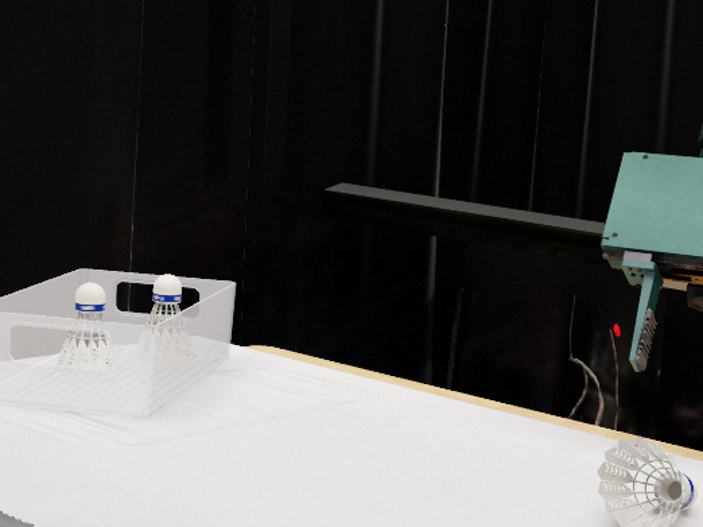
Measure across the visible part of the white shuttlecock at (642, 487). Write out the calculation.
Actual size ≈ 6.1 cm
Endpoints: (607, 450), (673, 520)
Size in pixels = √((673 − 607)² + (520 − 450)²) = 96 px
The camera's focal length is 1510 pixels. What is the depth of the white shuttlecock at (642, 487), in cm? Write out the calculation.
Depth = focal length × actual size ÷ size in pixels = 1510 × 6.1 ÷ 96 = 95.9 cm
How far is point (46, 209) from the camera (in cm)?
241.5
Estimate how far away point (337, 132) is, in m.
2.701
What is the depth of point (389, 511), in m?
0.994
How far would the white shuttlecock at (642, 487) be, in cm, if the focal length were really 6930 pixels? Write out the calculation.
Depth = focal length × actual size ÷ size in pixels = 6930 × 6.1 ÷ 96 = 440.3 cm
